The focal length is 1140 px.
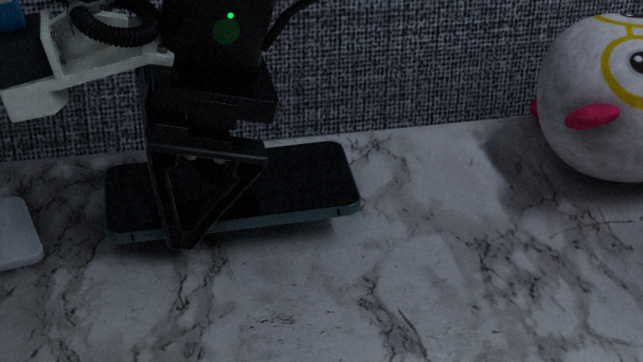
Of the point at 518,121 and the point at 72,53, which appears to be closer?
the point at 72,53

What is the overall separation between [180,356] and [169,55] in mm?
152

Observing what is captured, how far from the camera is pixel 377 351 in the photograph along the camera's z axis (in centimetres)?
56.8

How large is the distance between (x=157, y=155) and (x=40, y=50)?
7.9 cm

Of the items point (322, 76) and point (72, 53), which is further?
point (322, 76)

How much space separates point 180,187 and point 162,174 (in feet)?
0.18

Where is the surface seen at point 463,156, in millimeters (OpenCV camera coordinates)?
(91, -16, 734)

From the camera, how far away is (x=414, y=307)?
0.60 metres

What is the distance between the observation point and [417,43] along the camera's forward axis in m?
0.82

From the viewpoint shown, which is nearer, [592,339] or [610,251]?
[592,339]

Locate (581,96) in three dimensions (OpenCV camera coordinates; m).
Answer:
(0.152, -0.049, 0.664)

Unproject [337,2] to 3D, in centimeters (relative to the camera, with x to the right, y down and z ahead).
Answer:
(1.1, -12.4, 79.1)

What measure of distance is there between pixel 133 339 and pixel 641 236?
0.30m

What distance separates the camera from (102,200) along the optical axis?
0.68m

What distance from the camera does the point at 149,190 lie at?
648 millimetres

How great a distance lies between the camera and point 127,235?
616 mm

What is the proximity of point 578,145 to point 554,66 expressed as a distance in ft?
0.17

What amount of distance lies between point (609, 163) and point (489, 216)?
0.08 m

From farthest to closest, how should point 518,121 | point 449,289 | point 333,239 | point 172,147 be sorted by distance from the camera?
point 518,121 > point 333,239 > point 449,289 > point 172,147

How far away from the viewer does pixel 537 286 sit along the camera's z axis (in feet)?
2.02

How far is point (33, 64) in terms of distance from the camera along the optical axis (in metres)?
0.58

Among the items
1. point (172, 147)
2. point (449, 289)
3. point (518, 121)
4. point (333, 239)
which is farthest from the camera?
point (518, 121)

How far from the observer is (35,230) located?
64.3 centimetres
